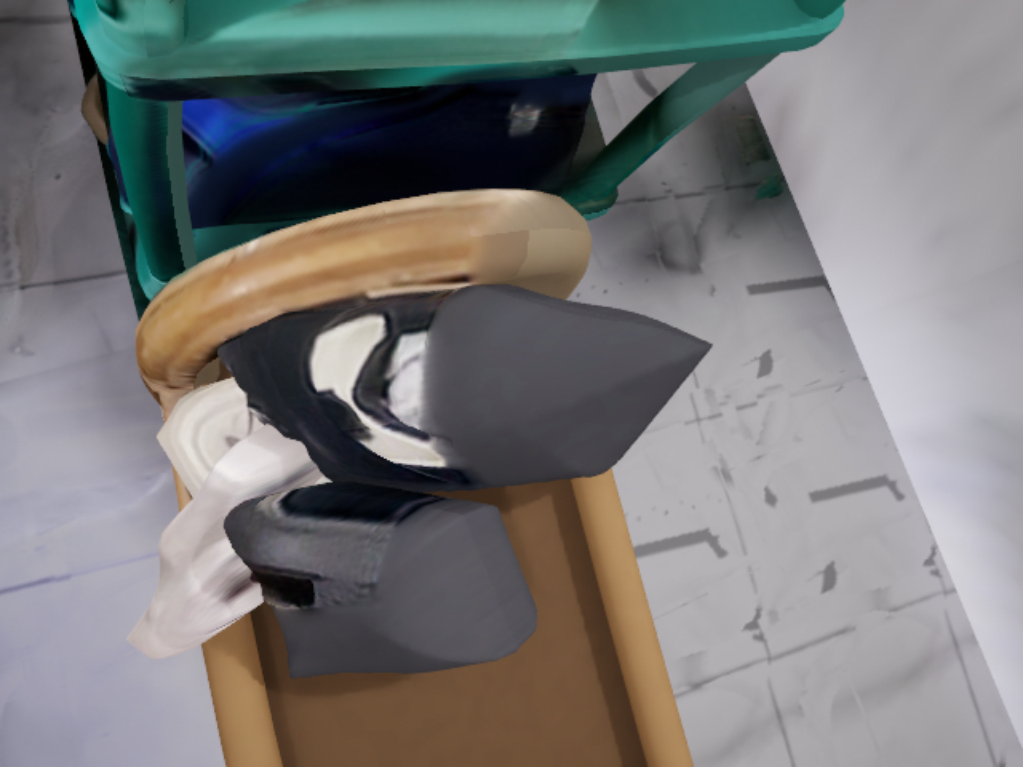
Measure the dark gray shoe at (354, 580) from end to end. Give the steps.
Physical span ≈ 9.9 cm
Endpoints: (262, 596), (515, 554)
Apparent span = √((515 − 262)² + (596 − 554)²) = 256 px
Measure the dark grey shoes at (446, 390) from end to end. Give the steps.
Physical span ≈ 18.5 cm
Endpoints: (251, 411), (698, 363)
Apparent span = √((698 − 251)² + (411 − 363)²) = 450 px
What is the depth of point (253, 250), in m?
0.24
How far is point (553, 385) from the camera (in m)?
0.26
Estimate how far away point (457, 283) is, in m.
0.24
